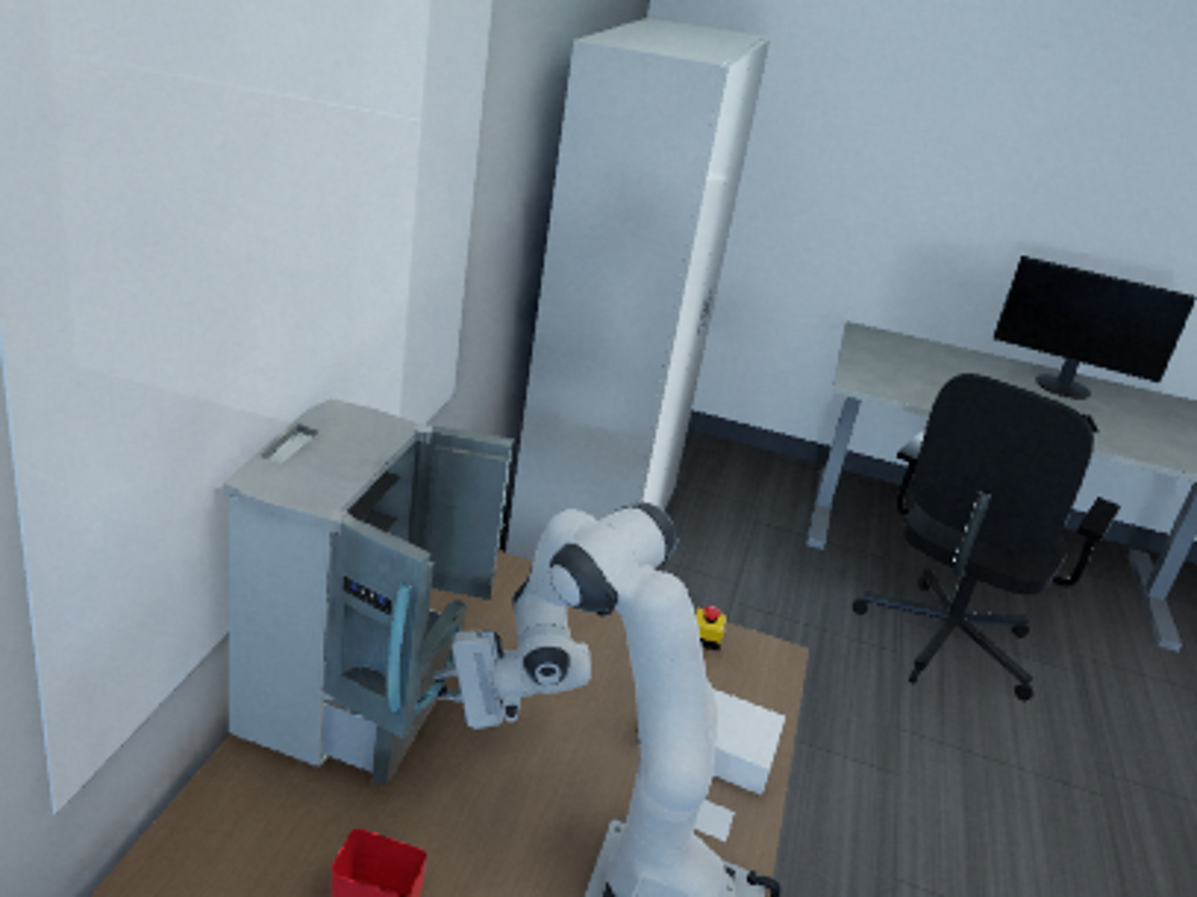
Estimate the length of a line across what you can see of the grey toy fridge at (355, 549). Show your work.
Physical size ≈ 67.0 cm
Edges: (307, 761), (387, 411)
Apparent size = √((387 − 307)² + (761 − 411)²) = 359 px
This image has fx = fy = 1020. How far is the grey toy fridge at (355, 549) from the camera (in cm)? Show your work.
Distance from the camera = focal length × physical size ÷ apparent size = 1020 × 67.0 ÷ 359 = 190.4 cm
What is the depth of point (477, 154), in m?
2.696
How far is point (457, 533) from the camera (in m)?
2.057
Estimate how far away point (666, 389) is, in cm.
326.0
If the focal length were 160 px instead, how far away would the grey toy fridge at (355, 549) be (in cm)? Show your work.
Distance from the camera = focal length × physical size ÷ apparent size = 160 × 67.0 ÷ 359 = 29.9 cm
